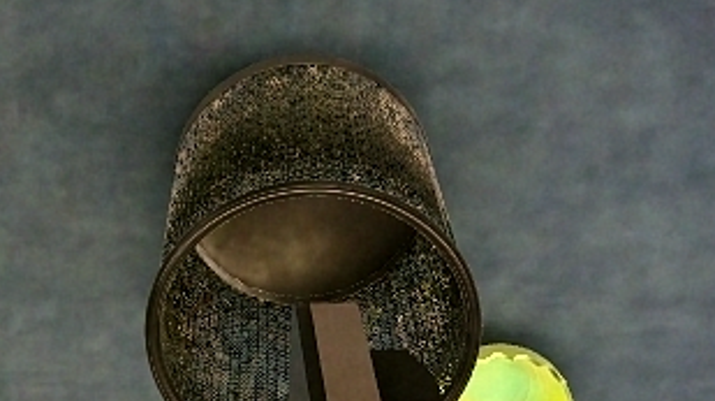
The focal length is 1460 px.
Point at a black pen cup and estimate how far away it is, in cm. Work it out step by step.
Location: (352, 177)
Endpoints: (146, 312), (446, 210)
Size in pixels = sqrt((446 - 146)**2 + (312 - 210)**2) = 317 px
Real size ~ 8.4 cm
Distance from the camera = focal length * real size / size in pixels = 1460 * 8.4 / 317 = 38.7 cm
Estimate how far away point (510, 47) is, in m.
0.443
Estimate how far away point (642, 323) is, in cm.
49.3
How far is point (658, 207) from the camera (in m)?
0.470
